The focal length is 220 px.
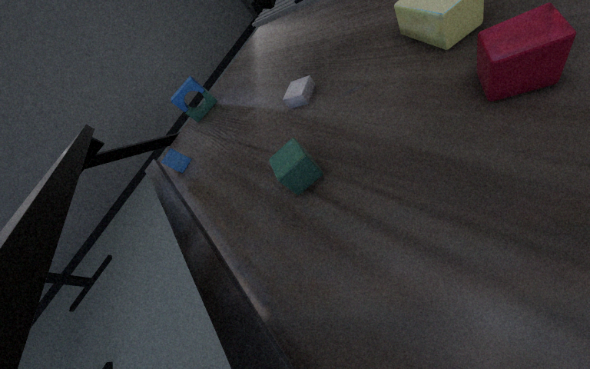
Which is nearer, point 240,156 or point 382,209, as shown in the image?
point 382,209

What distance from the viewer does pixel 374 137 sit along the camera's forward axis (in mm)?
171

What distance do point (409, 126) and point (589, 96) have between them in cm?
8.0

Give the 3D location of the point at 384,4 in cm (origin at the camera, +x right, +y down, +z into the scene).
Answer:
(10.5, -21.1, 25.2)

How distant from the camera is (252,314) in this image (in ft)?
0.505

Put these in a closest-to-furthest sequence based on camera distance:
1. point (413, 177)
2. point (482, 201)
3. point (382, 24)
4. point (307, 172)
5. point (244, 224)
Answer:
point (482, 201) → point (413, 177) → point (307, 172) → point (244, 224) → point (382, 24)

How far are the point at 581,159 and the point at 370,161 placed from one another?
98 mm

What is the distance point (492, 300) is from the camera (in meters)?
0.093

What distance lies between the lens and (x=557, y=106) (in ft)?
0.368

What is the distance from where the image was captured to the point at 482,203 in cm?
11.1

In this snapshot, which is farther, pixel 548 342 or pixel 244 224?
pixel 244 224

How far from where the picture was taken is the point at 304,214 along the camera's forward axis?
6.90 inches

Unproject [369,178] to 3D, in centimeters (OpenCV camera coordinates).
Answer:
(5.4, -0.4, 15.6)

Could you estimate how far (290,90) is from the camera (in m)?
0.252

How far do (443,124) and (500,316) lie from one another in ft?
0.360

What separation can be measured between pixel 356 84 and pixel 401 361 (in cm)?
21.5

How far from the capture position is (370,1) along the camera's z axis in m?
0.274
